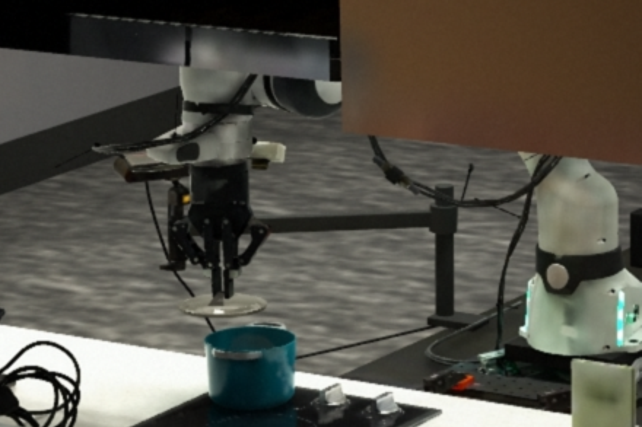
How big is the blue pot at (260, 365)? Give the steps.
Real span: about 11.0 cm
Edges: (206, 365), (294, 365)
Span in pixels = 294 - 206 = 88 px
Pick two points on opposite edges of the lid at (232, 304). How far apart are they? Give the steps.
Real span: about 11.0 cm
Edges: (179, 304), (267, 304)
Span in pixels = 267 - 179 = 88 px
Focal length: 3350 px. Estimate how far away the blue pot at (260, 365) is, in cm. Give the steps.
Depth = focal length * real span / span in pixels = 3350 * 11.0 / 88 = 418.8 cm
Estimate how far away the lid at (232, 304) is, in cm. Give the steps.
Depth = focal length * real span / span in pixels = 3350 * 11.0 / 88 = 418.8 cm
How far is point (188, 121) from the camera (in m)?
4.153
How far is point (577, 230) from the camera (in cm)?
460.7
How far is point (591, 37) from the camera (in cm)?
325.1
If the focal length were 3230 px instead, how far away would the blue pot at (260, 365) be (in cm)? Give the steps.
Depth = focal length * real span / span in pixels = 3230 * 11.0 / 88 = 403.8 cm
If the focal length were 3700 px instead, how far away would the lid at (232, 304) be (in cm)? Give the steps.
Depth = focal length * real span / span in pixels = 3700 * 11.0 / 88 = 462.5 cm
